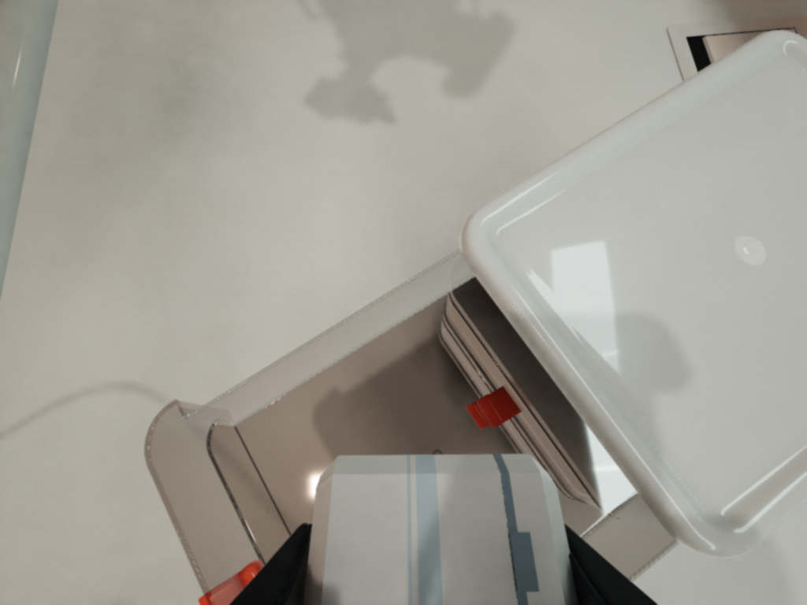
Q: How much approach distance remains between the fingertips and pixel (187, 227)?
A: The approach depth from the fingertips to pixel (187, 227) is about 25.0 centimeters.
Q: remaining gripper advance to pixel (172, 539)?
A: Measured along the approach axis, the fingertips are short of pixel (172, 539) by 14.1 centimeters.
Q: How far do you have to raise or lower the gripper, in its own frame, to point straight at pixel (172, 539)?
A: For the arm to point straight at pixel (172, 539), its up/down shift in gripper coordinates is 12.8 centimeters down.
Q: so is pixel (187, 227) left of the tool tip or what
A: Yes.
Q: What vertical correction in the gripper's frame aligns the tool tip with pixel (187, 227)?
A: The TCP, moving up or down in the gripper frame to center on pixel (187, 227), needs to go 5.5 centimeters up.
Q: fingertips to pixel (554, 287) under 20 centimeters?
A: Yes.
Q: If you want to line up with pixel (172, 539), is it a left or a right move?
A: To grasp pixel (172, 539), the jaws have to slide left.
